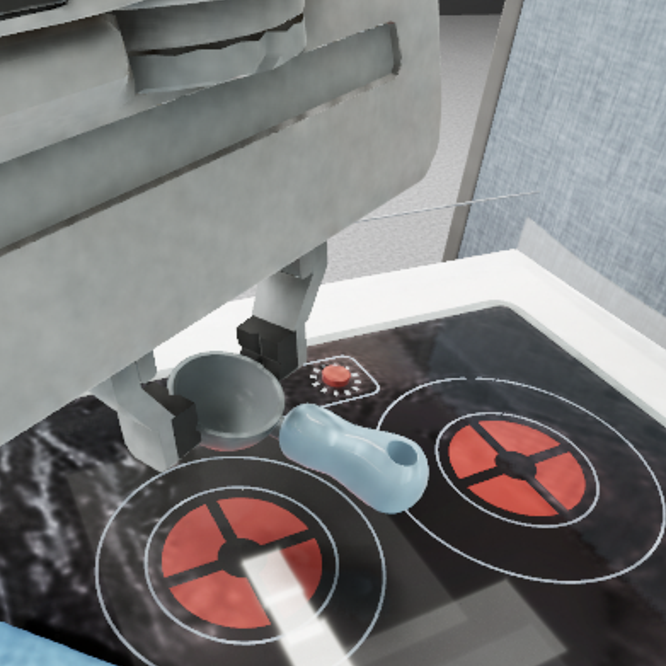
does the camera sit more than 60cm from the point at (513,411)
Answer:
Nope
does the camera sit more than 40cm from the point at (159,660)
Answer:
Nope
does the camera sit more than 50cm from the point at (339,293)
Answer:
Nope
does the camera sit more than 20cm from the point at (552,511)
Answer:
Yep
